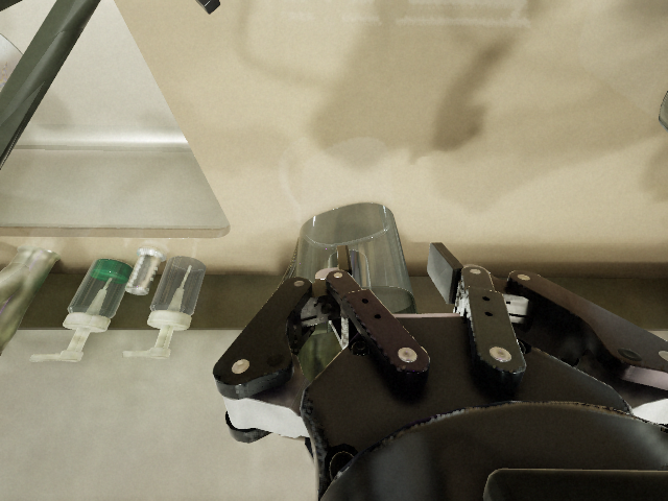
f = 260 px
Quick sanity check: the point at (665,304) more than 1 m out from the camera? Reply YES or NO.
NO

Quick sanity check: the soap dispenser at (90,307) more than 0.8 m out from the camera? Reply YES or NO.
NO

Quick sanity check: the point at (409,454) more than 0.06 m out from the camera? Reply YES or NO.
NO

Quick sanity check: the point at (53,222) more than 0.2 m out from the camera? Reply YES or NO.
YES

Quick sanity check: the point at (247,329) more than 0.2 m out from the camera? Reply YES or NO.
NO

Quick sanity check: the point at (442,347) more than 0.1 m out from the camera? Reply YES or NO.
NO

